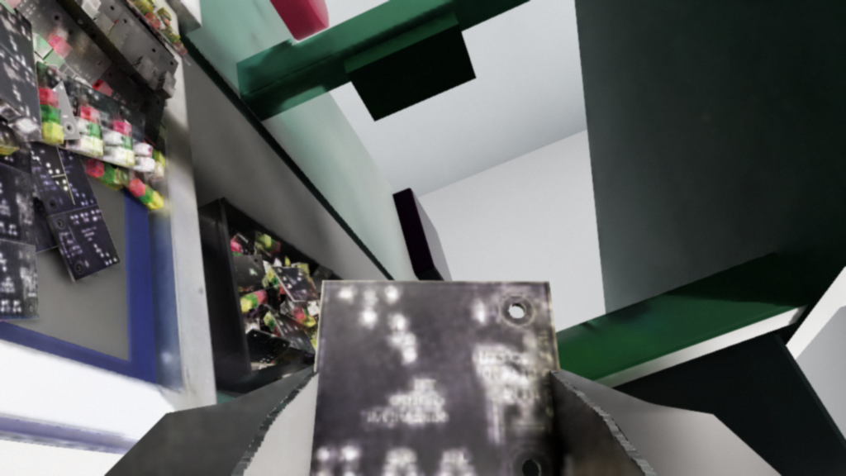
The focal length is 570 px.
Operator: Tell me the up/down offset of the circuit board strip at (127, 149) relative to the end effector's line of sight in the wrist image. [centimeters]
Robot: up 4.2
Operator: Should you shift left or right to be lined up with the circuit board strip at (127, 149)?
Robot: left
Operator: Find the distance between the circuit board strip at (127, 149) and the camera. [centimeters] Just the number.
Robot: 35.2
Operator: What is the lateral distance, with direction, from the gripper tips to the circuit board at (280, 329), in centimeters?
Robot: left 11.4
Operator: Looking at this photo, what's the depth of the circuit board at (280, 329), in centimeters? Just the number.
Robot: 45.1
